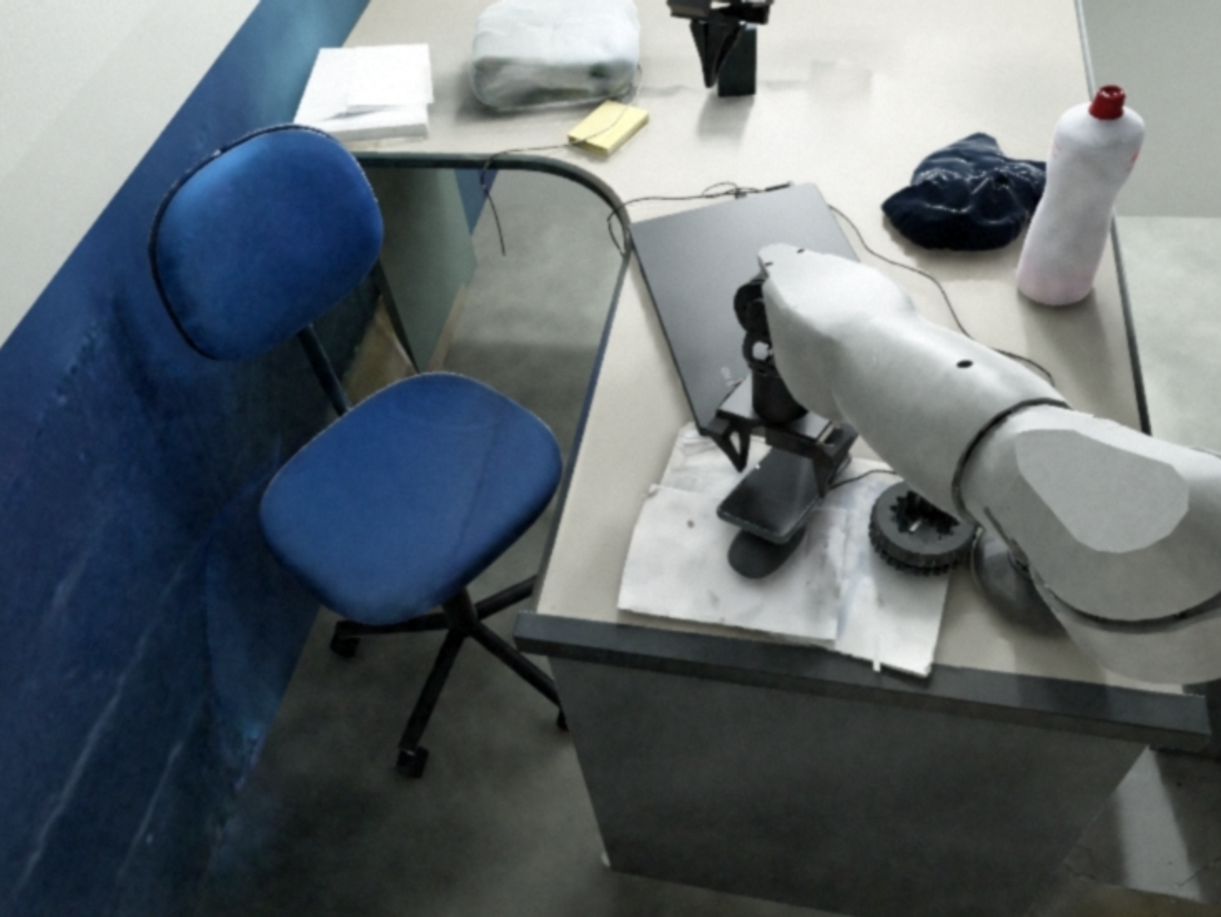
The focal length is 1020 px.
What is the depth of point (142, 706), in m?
1.465
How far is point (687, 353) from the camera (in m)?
1.202
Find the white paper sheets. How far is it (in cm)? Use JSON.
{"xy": [691, 576], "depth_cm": 102.7}
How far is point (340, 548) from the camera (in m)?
1.406
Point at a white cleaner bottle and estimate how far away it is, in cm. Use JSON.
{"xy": [1093, 170], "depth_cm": 104.4}
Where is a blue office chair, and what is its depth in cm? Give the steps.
Position in the image: (247, 268)
Edges: (257, 519), (487, 385)
Apparent span = sqrt((487 - 257)^2 + (519 - 385)^2) = 266 px
Physical span ≈ 39.5 cm
Distance = focal length * physical span / apparent span = 1020 * 39.5 / 266 = 151.5 cm
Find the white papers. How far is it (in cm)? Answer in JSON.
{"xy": [345, 122], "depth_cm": 162.7}
